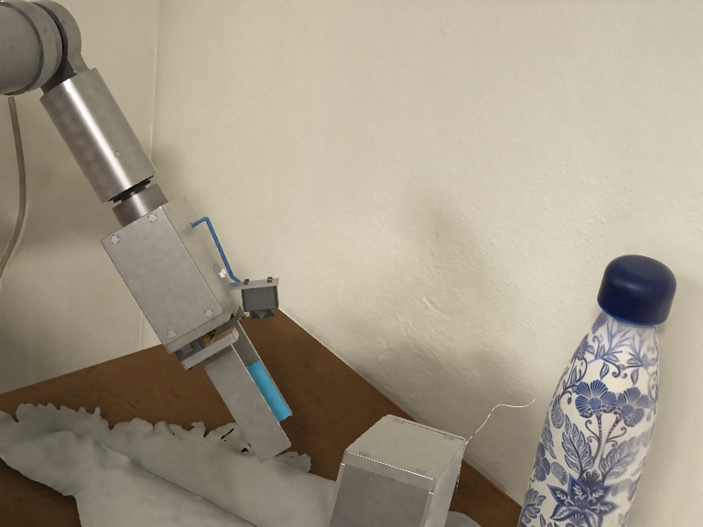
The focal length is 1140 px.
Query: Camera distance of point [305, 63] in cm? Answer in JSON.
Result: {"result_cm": 103.8}
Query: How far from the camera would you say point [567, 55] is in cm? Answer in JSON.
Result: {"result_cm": 80.6}
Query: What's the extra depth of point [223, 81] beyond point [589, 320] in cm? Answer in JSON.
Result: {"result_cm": 30.3}
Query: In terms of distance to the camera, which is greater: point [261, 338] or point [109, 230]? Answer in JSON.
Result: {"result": "point [109, 230]"}
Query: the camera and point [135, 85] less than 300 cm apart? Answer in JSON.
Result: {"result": true}
